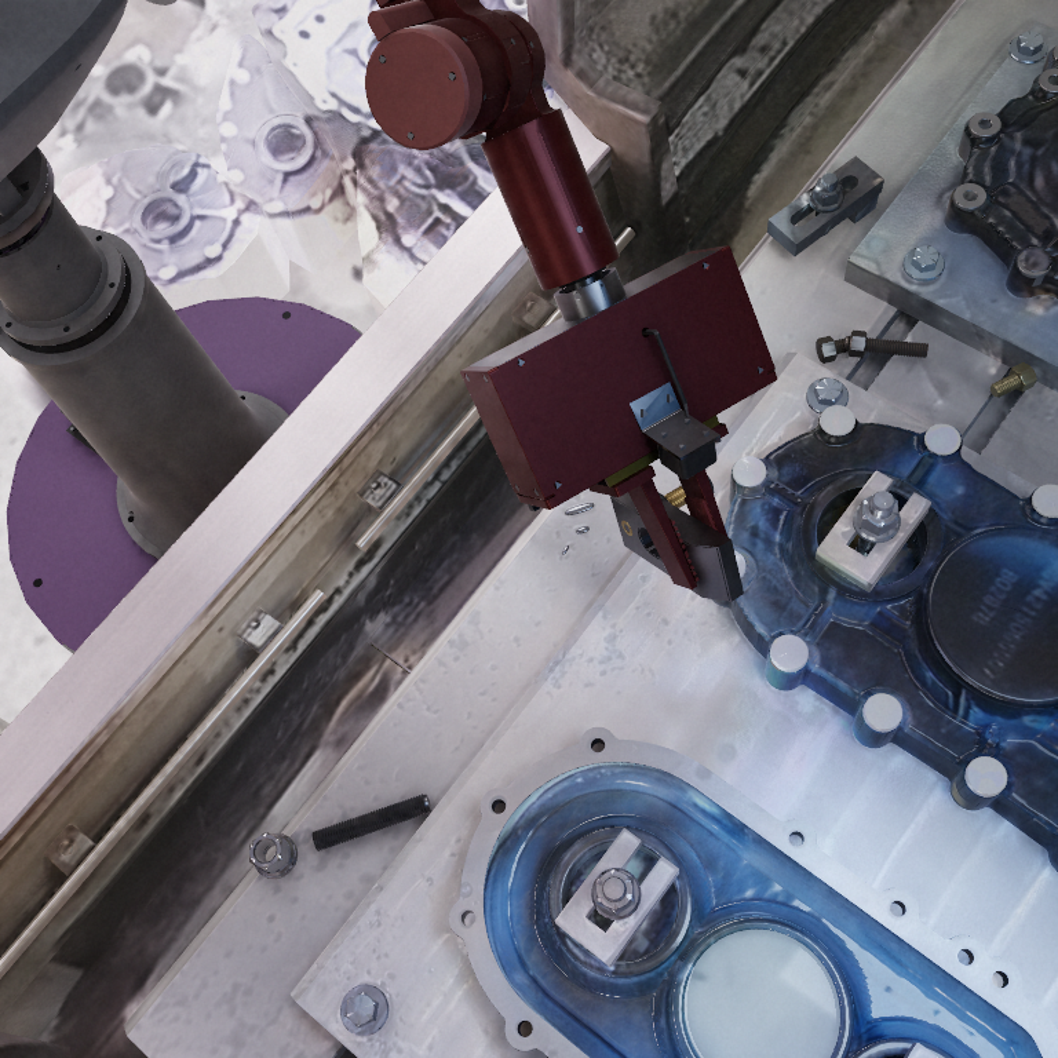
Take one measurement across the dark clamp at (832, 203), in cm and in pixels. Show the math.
Real span ~ 9.9 cm
Edges: (780, 243), (875, 172)
Span in the image = sqrt((875 - 780)**2 + (243 - 172)**2) = 119 px
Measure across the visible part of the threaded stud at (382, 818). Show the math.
Real span ~ 8.6 cm
Edges: (314, 842), (429, 802)
Span in the image = sqrt((429 - 314)**2 + (842 - 802)**2) = 122 px
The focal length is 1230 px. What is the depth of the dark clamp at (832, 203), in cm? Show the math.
Distance from the camera = focal length * real span / span in the image = 1230 * 9.9 / 119 = 102.3 cm
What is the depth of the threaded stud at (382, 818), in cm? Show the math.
Distance from the camera = focal length * real span / span in the image = 1230 * 8.6 / 122 = 86.7 cm
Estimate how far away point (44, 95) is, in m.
0.78
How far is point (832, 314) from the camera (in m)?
1.01
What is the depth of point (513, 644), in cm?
92.4
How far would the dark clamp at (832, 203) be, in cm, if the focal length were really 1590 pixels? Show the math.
Distance from the camera = focal length * real span / span in the image = 1590 * 9.9 / 119 = 132.3 cm
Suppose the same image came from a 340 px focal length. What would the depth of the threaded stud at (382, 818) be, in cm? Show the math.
Distance from the camera = focal length * real span / span in the image = 340 * 8.6 / 122 = 24.0 cm
